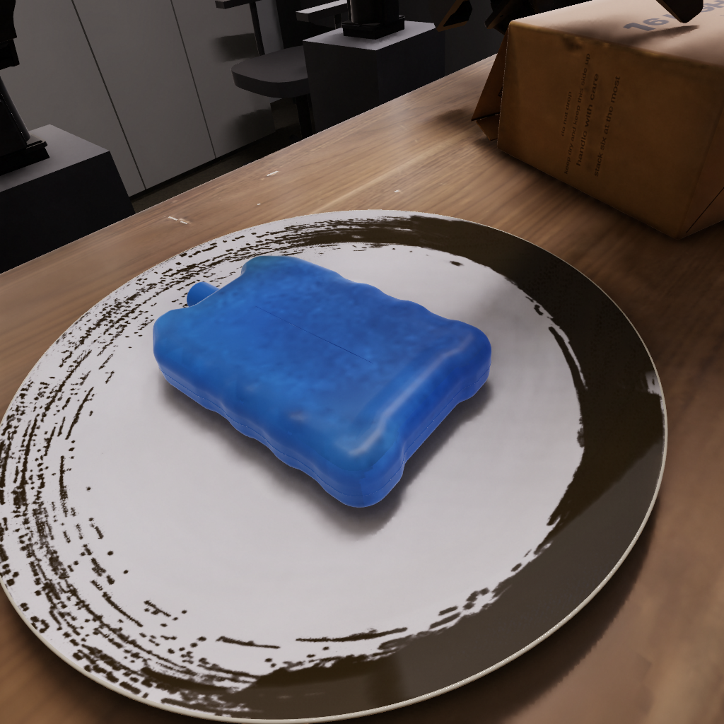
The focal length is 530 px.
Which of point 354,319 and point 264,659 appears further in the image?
point 354,319

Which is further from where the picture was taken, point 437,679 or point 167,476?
point 167,476

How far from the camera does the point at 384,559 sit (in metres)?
0.169

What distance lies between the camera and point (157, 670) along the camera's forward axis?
141mm

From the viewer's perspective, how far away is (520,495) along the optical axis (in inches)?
7.06

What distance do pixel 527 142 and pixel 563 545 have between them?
0.294 meters

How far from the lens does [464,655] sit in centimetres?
13.6

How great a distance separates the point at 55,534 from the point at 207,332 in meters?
0.091

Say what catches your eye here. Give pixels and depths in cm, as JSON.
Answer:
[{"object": "blue plastic freezer block", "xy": [309, 376], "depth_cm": 19.7}]

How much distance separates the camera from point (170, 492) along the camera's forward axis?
19.6 cm

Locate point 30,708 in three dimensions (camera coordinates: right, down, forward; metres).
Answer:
(-0.094, 0.099, 0.151)

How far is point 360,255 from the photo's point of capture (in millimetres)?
300

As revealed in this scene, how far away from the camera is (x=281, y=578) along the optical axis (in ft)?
0.549

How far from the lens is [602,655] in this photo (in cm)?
14.7

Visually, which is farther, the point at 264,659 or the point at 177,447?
the point at 177,447

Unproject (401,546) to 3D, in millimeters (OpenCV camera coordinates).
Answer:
(13, 60, 172)

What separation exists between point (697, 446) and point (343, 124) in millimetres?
395
